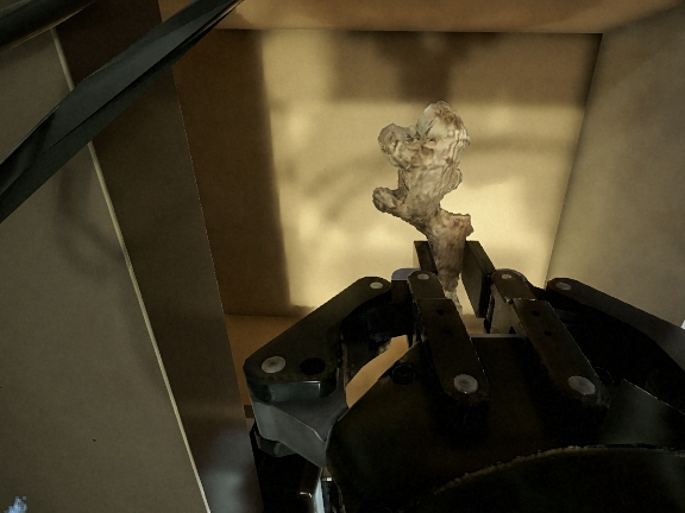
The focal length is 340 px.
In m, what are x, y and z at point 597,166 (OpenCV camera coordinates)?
(0.158, -0.055, 0.188)

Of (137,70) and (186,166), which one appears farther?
(186,166)

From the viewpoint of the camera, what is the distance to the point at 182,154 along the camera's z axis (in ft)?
0.408

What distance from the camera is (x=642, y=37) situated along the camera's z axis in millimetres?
153

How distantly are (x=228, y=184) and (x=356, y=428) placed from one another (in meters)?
0.240

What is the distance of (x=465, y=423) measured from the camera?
0.066m

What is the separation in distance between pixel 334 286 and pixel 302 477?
14.0 centimetres

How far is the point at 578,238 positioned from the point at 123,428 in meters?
0.261

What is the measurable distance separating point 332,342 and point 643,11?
20.8 cm

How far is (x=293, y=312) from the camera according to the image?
31.4 centimetres

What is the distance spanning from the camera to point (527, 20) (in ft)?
0.556

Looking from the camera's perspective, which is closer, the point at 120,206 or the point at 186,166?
the point at 120,206

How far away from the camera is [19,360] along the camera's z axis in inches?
5.03

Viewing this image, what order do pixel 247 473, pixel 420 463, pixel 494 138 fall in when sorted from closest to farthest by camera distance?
pixel 420 463, pixel 247 473, pixel 494 138

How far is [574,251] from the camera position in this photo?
21.2cm

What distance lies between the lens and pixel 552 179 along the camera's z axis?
226mm

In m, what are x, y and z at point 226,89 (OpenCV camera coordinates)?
(-0.077, -0.115, 0.246)

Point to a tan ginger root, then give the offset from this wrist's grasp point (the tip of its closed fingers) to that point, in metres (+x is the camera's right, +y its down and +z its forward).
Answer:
(415, 149), offset (-0.023, -0.043, -0.038)
